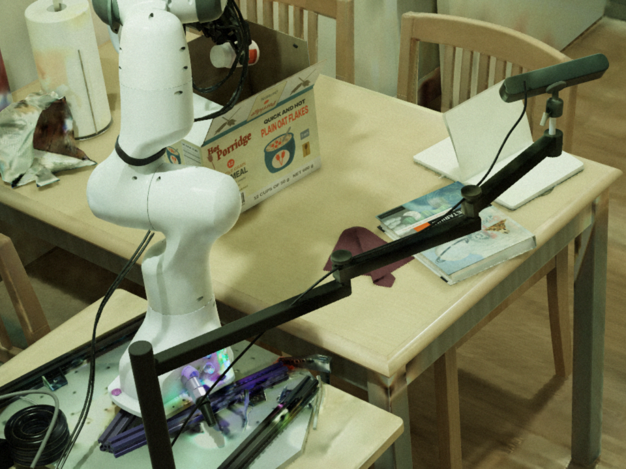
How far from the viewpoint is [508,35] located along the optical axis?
3286mm

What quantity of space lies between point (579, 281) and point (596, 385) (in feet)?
0.927

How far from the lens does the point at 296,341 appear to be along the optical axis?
2.718 metres

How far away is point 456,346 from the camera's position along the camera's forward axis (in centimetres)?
316.9

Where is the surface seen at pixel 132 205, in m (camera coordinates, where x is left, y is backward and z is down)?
(0.282, -2.340, -0.045)

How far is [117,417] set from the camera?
248.8cm

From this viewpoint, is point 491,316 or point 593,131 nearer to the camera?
point 491,316

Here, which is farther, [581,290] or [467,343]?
[467,343]

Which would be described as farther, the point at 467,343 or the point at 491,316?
the point at 467,343

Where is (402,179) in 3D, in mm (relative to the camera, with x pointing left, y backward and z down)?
(-181, -3022, -111)

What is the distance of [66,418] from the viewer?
96.90 inches

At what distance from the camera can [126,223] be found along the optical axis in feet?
7.780

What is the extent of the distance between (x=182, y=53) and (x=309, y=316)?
2.019 feet

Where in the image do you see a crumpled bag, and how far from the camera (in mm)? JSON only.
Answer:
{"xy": [25, 153], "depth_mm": 3117}

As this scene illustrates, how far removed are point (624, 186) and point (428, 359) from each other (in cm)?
181.8

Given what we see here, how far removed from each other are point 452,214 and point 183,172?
2.291ft

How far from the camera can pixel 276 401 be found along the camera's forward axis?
8.273 feet

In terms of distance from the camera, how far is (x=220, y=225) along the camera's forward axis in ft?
7.600
